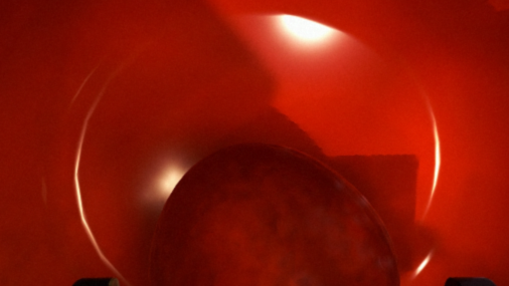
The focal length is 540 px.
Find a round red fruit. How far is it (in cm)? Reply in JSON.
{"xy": [238, 240], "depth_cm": 7.9}
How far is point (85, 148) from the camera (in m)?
0.11
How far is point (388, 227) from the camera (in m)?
0.12
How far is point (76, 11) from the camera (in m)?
0.09
